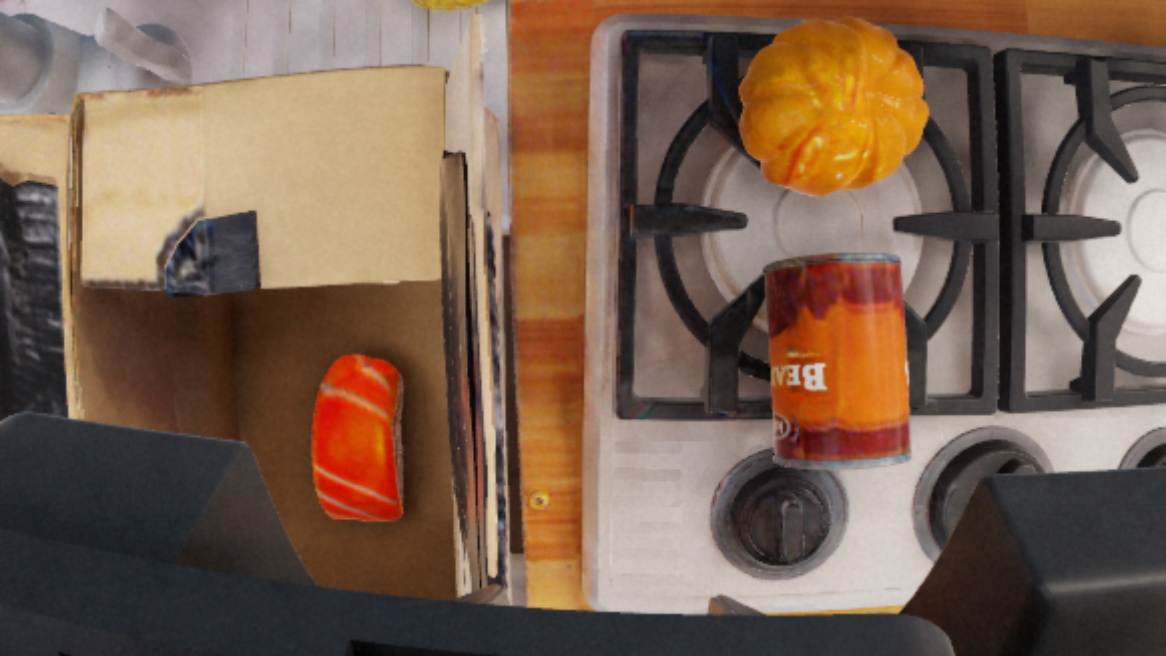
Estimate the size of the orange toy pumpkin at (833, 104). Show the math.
True size ≈ 6.1 cm
Endpoints: (738, 125), (923, 85)
Size in the image = √((923 − 738)² + (125 − 85)²) = 189 px
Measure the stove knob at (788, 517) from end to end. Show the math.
True size ≈ 3.5 cm
Endpoints: (730, 517), (830, 517)
Size in the image = 830 − 730 = 100 px
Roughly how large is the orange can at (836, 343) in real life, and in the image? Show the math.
True size ≈ 6.4 cm
Endpoints: (832, 252), (843, 469)
Size in the image = √((843 − 832)² + (469 − 252)²) = 217 px
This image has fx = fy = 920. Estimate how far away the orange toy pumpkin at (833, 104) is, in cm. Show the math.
Distance from the camera = focal length × true size / size in the image = 920 × 6.1 / 189 = 29.7 cm
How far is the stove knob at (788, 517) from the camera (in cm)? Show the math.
Distance from the camera = focal length × true size / size in the image = 920 × 3.5 / 100 = 32.2 cm
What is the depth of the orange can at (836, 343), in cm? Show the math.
Distance from the camera = focal length × true size / size in the image = 920 × 6.4 / 217 = 27.1 cm
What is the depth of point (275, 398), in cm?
32.8
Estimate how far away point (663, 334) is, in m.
0.322
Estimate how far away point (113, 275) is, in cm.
22.0
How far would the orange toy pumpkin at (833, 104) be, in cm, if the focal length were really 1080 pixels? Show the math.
Distance from the camera = focal length × true size / size in the image = 1080 × 6.1 / 189 = 34.9 cm
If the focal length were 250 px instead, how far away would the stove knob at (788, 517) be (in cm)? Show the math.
Distance from the camera = focal length × true size / size in the image = 250 × 3.5 / 100 = 8.8 cm
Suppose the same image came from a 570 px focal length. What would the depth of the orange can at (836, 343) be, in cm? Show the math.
Distance from the camera = focal length × true size / size in the image = 570 × 6.4 / 217 = 16.8 cm
